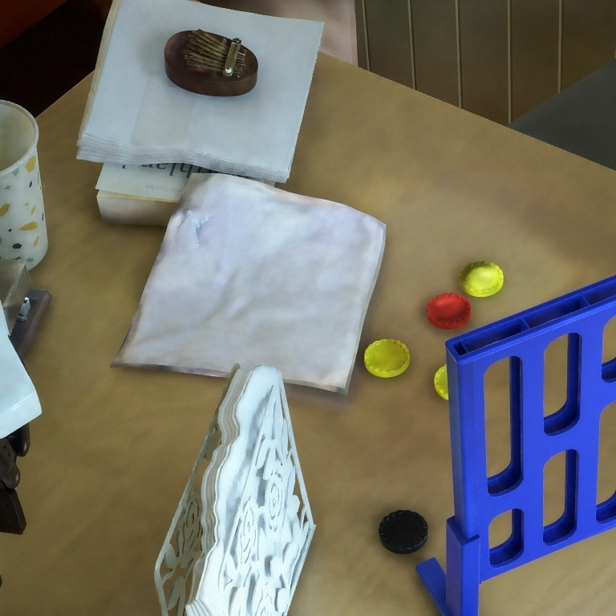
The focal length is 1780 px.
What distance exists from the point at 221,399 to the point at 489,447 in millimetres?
234

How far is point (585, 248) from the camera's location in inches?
50.78

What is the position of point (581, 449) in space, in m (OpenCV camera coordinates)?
(0.152, 0.079, 0.991)

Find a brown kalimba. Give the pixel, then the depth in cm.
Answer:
(213, 66), 135.7 cm

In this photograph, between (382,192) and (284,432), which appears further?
(382,192)

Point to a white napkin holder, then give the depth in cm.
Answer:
(301, 536), 111.0 cm

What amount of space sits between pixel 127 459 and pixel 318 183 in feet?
0.957

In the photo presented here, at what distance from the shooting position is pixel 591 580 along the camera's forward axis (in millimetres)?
1092

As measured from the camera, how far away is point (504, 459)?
1.163 m

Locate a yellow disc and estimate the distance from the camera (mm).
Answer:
(387, 365), 1221 mm

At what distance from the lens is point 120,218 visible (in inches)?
53.04

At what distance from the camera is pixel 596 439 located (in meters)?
0.991

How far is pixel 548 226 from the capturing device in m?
1.309

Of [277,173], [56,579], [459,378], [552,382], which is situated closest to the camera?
[459,378]

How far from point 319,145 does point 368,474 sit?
33.0cm

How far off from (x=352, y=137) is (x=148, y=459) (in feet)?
1.125

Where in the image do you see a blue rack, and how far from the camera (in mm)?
(599, 303), 914 mm

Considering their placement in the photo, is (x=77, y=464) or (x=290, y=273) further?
(x=290, y=273)

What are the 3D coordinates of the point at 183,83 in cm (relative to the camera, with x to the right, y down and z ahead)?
(-9.5, -17.1, 135.6)

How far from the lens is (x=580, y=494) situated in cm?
102.1

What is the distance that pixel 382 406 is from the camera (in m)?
1.204

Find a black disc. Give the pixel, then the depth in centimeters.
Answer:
(399,538), 112.0 centimeters
